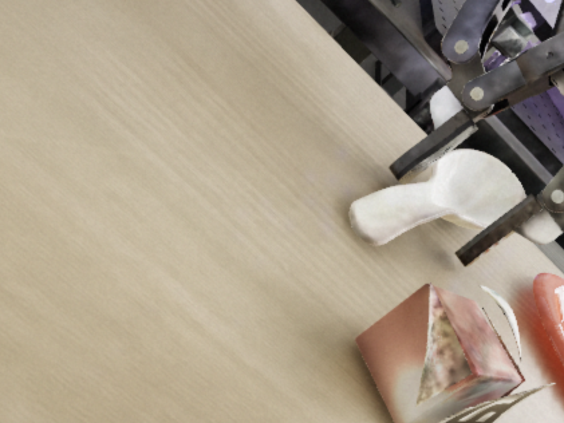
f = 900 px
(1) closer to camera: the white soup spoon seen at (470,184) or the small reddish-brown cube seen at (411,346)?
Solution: The small reddish-brown cube.
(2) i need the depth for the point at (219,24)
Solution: ~0.337 meters.
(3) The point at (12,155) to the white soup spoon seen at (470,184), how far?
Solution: ~0.262 meters.
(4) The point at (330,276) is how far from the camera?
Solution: ~0.266 meters.
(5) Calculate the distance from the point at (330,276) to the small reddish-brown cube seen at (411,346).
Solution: ~0.039 meters.
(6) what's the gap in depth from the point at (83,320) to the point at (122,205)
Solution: ~0.036 meters.
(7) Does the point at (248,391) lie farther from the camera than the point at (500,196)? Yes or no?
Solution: No.
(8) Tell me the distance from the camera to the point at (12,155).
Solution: ~0.191 meters.
